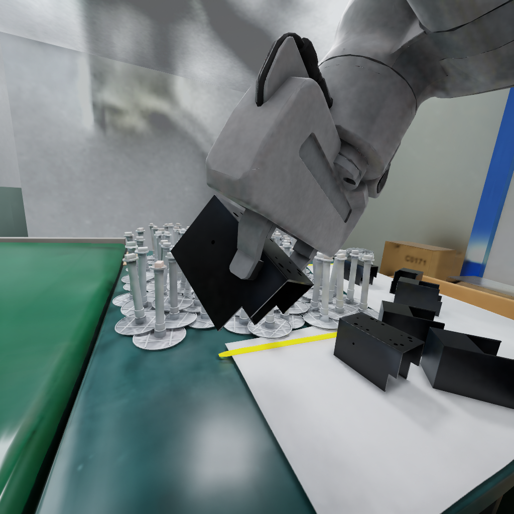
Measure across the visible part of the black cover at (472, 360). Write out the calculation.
Physical span ≈ 9.9 cm
Opposite edges: (464, 396), (479, 336)
Span in pixels = √((479 - 464)² + (396 - 336)²) = 62 px
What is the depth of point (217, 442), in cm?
26.8
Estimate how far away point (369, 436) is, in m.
0.28
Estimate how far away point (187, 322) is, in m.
0.51
